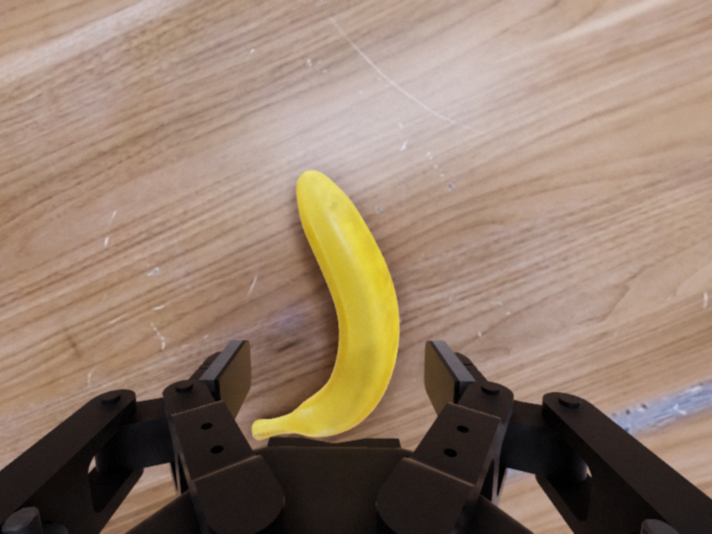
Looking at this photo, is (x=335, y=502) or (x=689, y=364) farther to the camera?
(x=689, y=364)

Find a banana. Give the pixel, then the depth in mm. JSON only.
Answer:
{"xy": [348, 253], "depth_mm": 190}

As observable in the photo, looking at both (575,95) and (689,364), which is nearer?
(575,95)

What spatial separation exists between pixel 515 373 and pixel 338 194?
16.8 centimetres

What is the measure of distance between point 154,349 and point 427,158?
21.6 cm

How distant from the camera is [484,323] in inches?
9.42

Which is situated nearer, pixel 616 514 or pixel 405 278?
pixel 616 514

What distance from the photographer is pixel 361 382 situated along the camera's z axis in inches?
8.03

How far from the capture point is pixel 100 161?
20.7 cm

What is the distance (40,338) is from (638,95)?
404 mm

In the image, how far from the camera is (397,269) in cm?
23.0

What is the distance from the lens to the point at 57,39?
0.194 meters

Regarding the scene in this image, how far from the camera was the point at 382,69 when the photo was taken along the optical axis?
0.688 ft

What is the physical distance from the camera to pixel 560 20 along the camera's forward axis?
0.696ft

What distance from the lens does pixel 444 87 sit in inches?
8.41

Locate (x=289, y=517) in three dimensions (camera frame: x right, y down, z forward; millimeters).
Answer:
(-12, 43, 61)

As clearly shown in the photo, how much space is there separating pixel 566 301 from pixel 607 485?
18.4cm

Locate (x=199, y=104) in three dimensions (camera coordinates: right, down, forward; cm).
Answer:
(-9.5, -9.7, 20.6)
